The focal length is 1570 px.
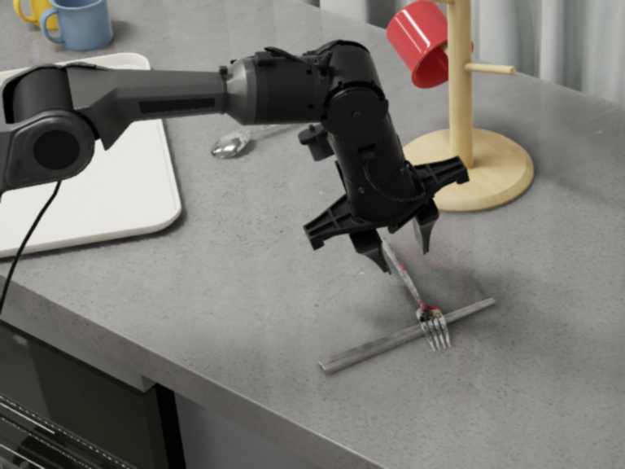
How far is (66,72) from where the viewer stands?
132.1 cm

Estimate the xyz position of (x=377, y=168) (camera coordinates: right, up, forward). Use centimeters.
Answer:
(5.7, 5.8, 138.4)

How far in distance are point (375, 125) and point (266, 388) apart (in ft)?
0.873

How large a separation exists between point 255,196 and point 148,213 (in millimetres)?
115

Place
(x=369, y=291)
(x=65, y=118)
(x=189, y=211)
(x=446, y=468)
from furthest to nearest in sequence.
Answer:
(x=189, y=211)
(x=369, y=291)
(x=446, y=468)
(x=65, y=118)

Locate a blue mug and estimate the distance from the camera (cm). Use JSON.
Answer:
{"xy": [82, 22], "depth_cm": 193.0}

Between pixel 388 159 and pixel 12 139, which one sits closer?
pixel 12 139

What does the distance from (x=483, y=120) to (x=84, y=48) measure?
0.520 meters

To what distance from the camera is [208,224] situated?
1.642m

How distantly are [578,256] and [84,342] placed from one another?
1.626 ft

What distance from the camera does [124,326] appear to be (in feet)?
4.969

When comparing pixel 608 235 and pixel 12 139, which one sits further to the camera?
pixel 608 235

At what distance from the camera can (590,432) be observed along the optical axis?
1355 millimetres

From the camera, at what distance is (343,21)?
197.4 centimetres

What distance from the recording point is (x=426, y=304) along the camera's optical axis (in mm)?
1510

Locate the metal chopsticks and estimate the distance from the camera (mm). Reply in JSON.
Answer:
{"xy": [368, 349], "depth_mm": 1453}

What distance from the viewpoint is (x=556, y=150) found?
67.29 inches

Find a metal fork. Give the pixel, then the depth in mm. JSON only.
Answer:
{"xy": [430, 311], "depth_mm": 1477}

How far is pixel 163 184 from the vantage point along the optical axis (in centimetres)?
170.4

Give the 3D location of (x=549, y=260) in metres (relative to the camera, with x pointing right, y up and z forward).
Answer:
(0.234, -0.026, 1.553)

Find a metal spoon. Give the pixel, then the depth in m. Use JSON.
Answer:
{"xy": [228, 143], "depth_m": 1.741}
